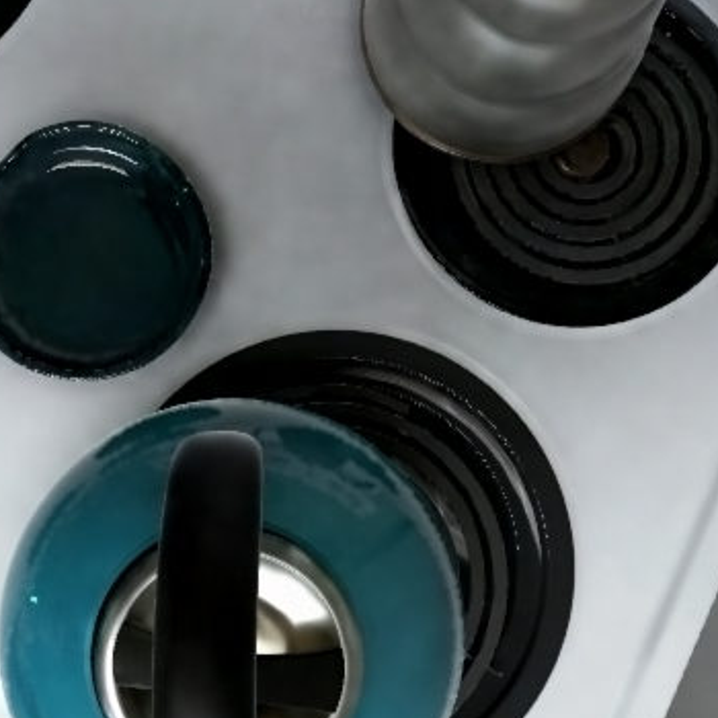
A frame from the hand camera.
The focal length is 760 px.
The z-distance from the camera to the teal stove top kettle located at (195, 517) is 0.20 m.
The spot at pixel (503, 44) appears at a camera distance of 0.35 m.
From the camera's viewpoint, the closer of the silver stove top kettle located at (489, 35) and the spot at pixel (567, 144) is the silver stove top kettle located at (489, 35).
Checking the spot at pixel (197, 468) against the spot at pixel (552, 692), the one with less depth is the spot at pixel (197, 468).
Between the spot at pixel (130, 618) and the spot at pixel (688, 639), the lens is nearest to the spot at pixel (130, 618).
